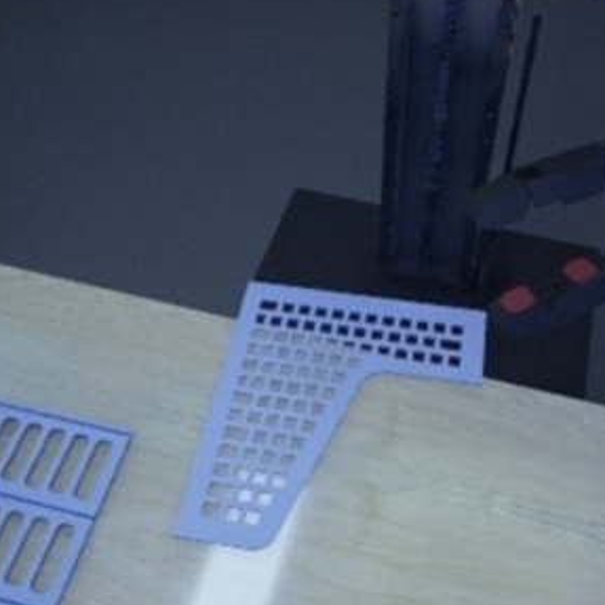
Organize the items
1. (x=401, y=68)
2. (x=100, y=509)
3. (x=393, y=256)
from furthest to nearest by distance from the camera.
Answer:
(x=393, y=256) → (x=401, y=68) → (x=100, y=509)

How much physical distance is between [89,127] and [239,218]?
53.3 cm

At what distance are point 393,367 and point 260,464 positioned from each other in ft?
0.52

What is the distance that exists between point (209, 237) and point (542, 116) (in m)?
0.92

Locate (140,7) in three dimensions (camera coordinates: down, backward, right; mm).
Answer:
(-905, -2493, -498)

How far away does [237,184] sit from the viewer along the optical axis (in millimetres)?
2021

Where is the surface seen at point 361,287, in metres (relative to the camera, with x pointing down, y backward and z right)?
(-0.024, -1.296, 0.091)

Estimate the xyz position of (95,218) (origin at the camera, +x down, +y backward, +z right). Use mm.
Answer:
(-202, -1974, -489)

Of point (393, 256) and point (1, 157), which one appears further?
point (1, 157)

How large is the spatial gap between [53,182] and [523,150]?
3.835ft

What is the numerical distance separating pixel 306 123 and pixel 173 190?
0.40 m

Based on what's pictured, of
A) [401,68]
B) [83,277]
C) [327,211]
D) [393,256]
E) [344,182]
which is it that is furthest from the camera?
[344,182]

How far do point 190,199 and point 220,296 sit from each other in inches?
12.09

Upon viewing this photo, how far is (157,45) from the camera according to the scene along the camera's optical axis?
237.3cm

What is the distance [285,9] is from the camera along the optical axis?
2455 mm

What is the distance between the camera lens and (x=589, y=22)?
2.35 metres

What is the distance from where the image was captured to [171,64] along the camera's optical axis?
2.32m

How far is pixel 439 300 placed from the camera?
4.123ft

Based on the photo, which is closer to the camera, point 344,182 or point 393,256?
point 393,256

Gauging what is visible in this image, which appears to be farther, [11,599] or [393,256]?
[393,256]

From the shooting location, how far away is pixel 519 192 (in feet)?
2.56

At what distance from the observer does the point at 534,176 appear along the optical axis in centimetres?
80.9

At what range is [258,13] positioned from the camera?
8.030ft
